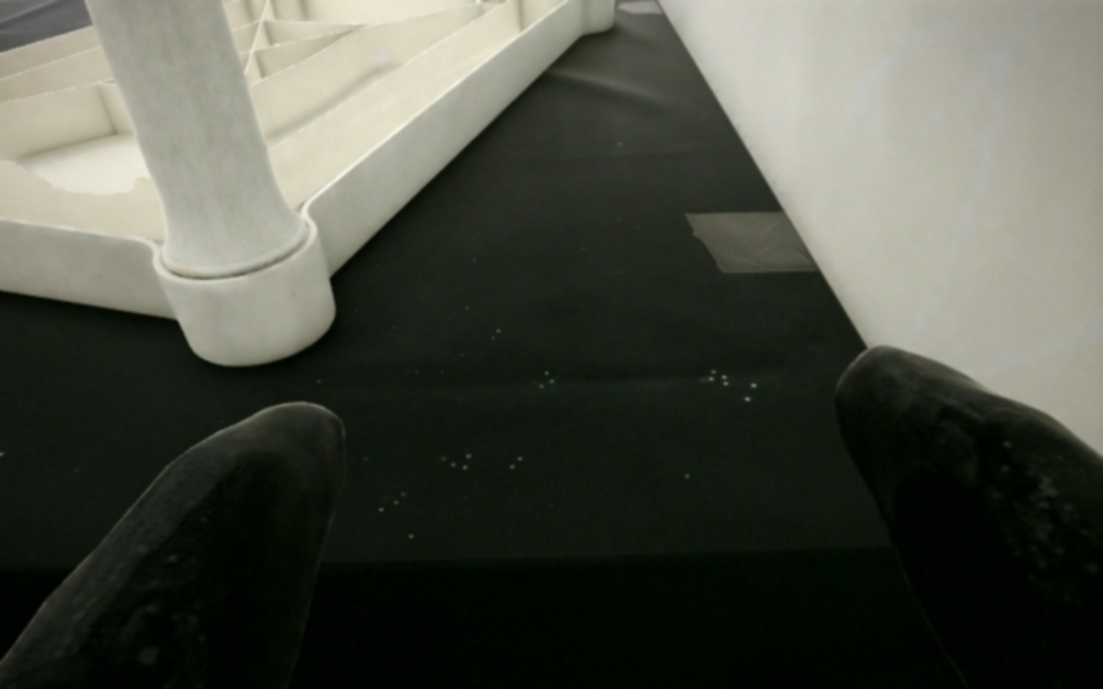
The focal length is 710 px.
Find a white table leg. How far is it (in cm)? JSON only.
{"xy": [201, 69], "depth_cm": 22.2}
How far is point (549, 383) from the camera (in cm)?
26.1
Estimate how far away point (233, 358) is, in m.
0.27
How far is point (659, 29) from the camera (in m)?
0.69
